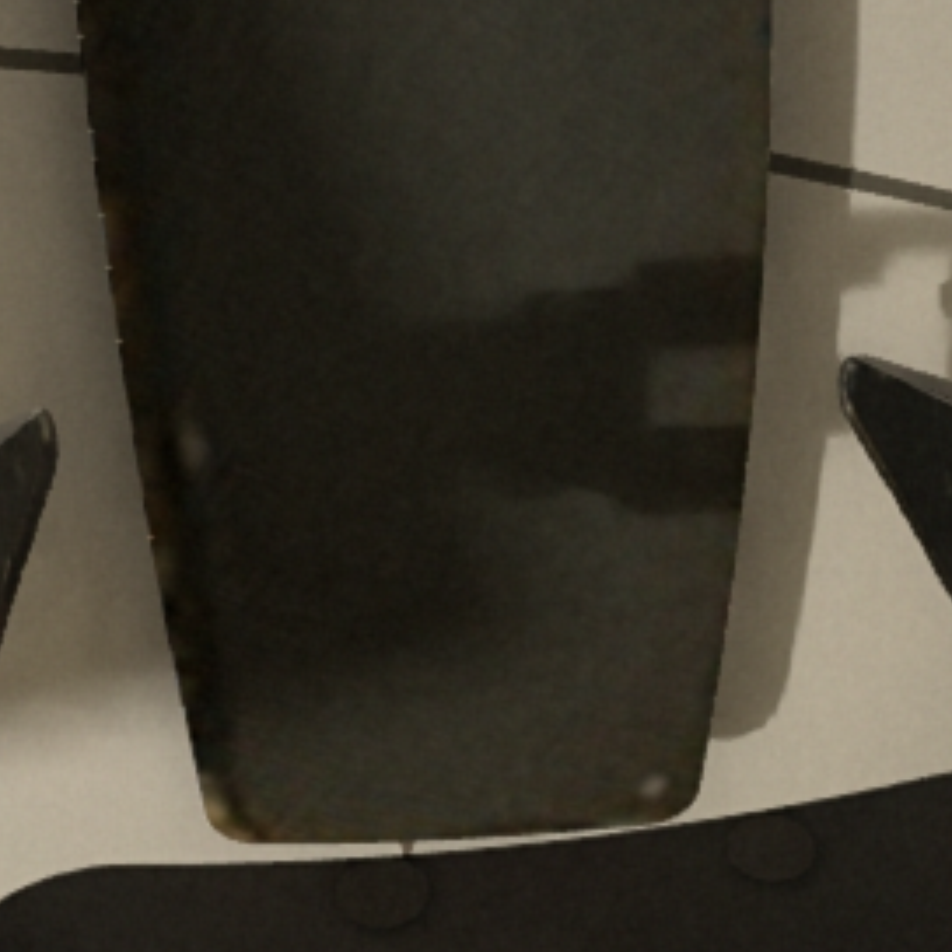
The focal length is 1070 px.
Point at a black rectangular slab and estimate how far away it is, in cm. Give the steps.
Position in the image: (386, 376)
Edges: (105, 248), (766, 213)
Size in pixels = √((766 - 105)² + (248 - 213)²) = 662 px
Real size ≈ 8.5 cm
Depth = focal length · real size / size in pixels = 1070 · 8.5 / 662 = 13.7 cm
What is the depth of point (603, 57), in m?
0.123
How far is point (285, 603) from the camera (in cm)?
15.3
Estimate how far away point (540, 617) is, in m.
0.153
